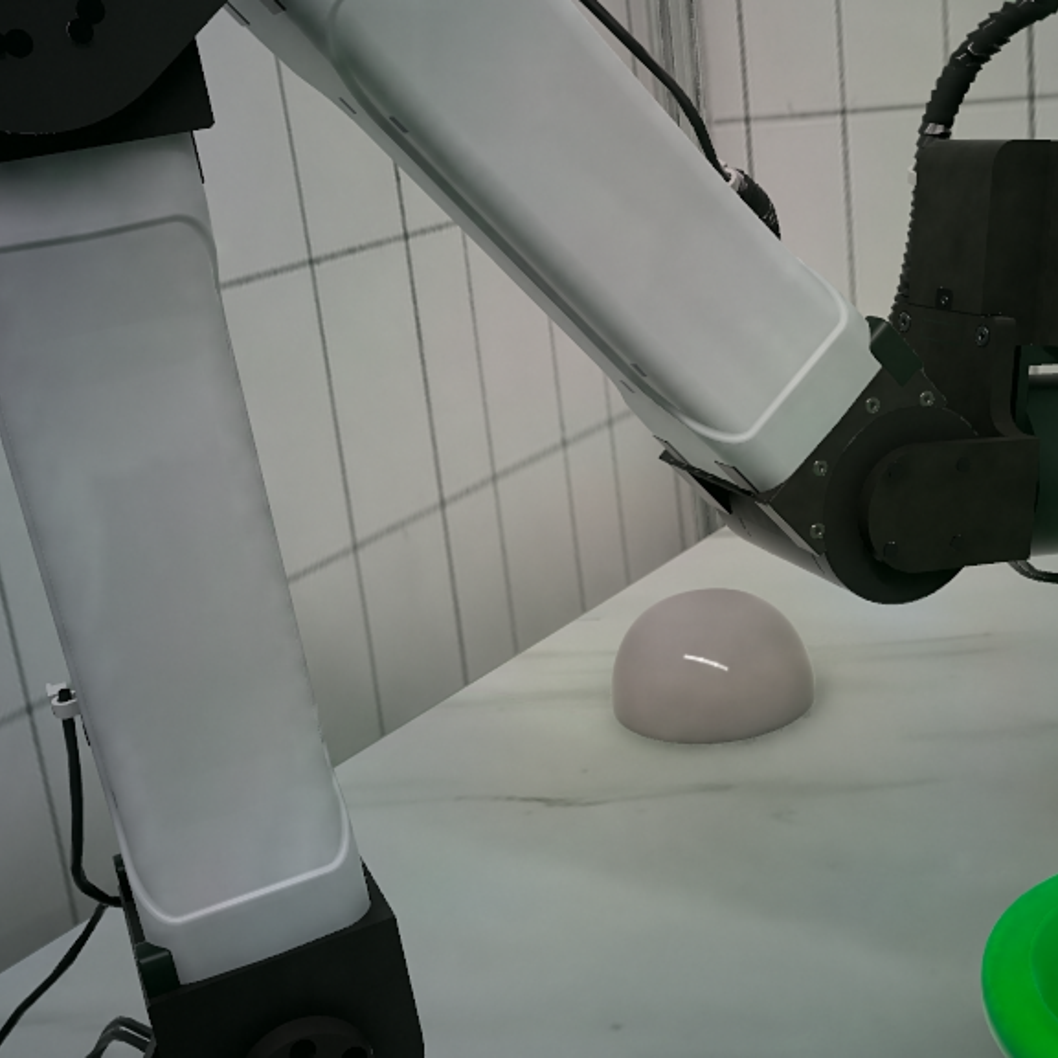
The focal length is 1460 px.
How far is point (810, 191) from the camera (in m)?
1.066
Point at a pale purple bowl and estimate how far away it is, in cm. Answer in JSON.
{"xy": [735, 669], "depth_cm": 76.5}
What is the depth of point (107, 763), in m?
0.344
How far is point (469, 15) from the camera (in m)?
0.328
